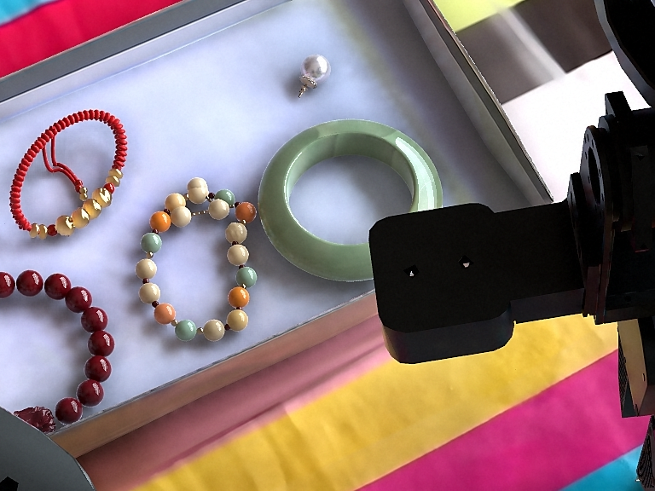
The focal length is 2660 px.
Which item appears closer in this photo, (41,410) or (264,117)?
(41,410)

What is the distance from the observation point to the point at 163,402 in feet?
3.812

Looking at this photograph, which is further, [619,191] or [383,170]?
[383,170]

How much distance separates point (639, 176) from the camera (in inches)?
35.11

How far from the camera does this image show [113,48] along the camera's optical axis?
124.5 centimetres

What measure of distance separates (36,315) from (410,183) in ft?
0.592

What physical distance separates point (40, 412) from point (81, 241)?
9.5 cm

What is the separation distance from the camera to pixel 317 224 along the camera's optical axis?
1219mm

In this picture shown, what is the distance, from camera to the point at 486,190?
122.6cm

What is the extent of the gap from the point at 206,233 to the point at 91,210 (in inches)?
2.11

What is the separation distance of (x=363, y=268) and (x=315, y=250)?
0.076 ft

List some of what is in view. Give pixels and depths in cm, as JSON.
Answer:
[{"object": "multicolour bead bracelet", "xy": [157, 223], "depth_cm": 121.0}, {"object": "pearl earring", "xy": [315, 65], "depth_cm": 124.5}, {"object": "red cord bracelet", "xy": [100, 195], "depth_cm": 121.6}, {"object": "green jade bangle", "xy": [276, 222], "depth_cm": 120.0}, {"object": "dark red bead bracelet", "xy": [101, 341], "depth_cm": 117.7}]

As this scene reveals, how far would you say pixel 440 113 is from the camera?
1247mm

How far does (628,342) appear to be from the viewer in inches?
40.03

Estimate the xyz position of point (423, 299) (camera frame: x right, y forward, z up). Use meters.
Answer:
(0.034, 0.950, -0.019)

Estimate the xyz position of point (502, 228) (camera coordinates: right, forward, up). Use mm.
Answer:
(63, 960, 6)

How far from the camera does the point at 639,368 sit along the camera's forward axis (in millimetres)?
997
